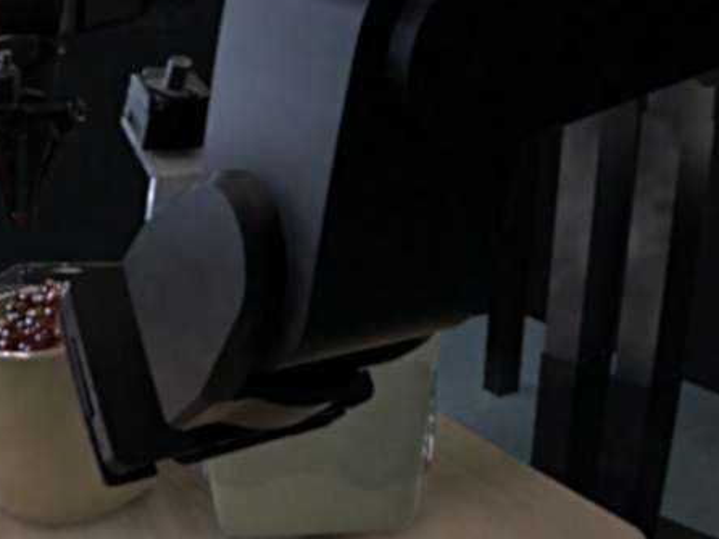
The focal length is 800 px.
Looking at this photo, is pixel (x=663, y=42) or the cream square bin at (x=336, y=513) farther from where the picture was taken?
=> the cream square bin at (x=336, y=513)
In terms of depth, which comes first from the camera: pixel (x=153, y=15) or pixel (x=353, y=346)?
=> pixel (x=353, y=346)
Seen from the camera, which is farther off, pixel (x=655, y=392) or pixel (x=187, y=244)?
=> pixel (x=655, y=392)
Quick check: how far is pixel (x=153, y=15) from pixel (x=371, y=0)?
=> 29.4 inches
